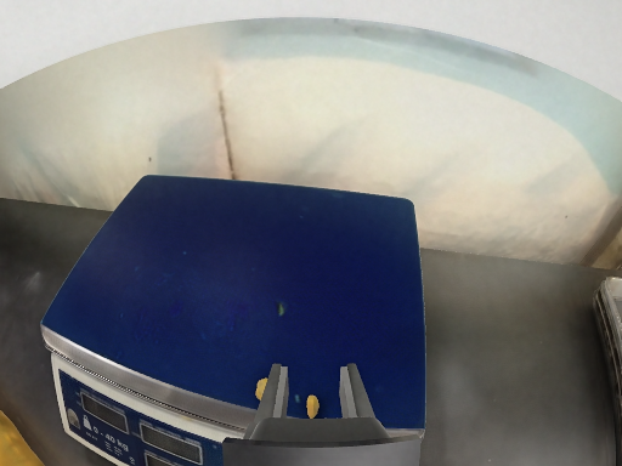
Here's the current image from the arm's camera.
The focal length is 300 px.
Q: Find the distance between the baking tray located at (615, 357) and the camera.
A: approximately 21.7 centimeters
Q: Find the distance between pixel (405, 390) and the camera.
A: approximately 16.5 centimeters
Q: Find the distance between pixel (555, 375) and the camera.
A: approximately 25.1 centimeters
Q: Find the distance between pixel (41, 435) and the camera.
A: approximately 18.7 centimeters
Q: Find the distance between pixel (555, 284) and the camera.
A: approximately 34.5 centimeters
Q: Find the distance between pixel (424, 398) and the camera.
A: approximately 16.0 centimeters
